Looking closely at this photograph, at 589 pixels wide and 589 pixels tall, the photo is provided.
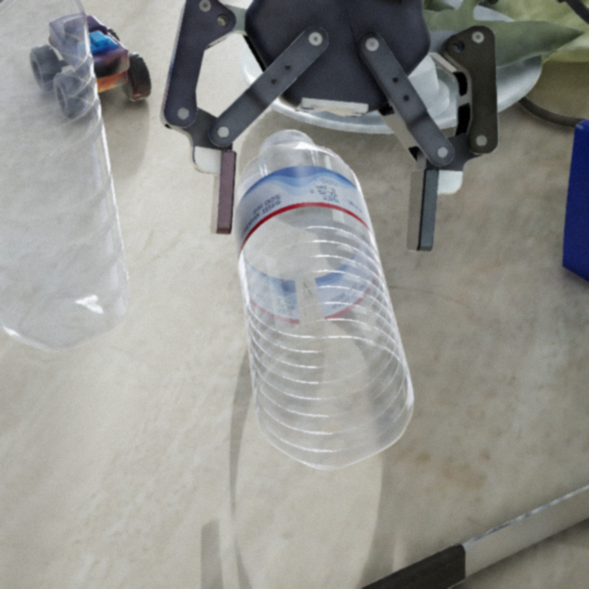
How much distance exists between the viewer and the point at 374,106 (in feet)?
2.008

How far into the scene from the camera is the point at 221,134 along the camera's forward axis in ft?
1.950

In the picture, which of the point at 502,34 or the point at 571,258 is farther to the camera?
the point at 502,34

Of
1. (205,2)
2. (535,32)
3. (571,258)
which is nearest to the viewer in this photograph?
(205,2)

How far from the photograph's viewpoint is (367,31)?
60.8 cm

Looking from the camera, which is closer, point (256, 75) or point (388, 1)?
point (388, 1)

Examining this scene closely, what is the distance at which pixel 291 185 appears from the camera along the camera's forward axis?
607 mm

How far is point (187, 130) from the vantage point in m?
0.598

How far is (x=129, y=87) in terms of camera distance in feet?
2.637

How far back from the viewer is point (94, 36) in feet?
2.563

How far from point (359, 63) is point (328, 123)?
0.413ft

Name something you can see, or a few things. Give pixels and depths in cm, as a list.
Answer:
- clear plastic bottle (307, 320): 53.1 cm

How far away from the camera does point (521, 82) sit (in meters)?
0.767

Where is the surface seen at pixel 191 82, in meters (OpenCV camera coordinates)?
(-0.044, -0.092, 0.592)

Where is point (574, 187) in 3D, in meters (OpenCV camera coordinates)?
(0.127, -0.049, 0.621)

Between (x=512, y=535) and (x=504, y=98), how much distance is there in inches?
12.60

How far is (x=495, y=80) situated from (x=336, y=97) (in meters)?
0.073

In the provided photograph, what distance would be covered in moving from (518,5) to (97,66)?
0.260 metres
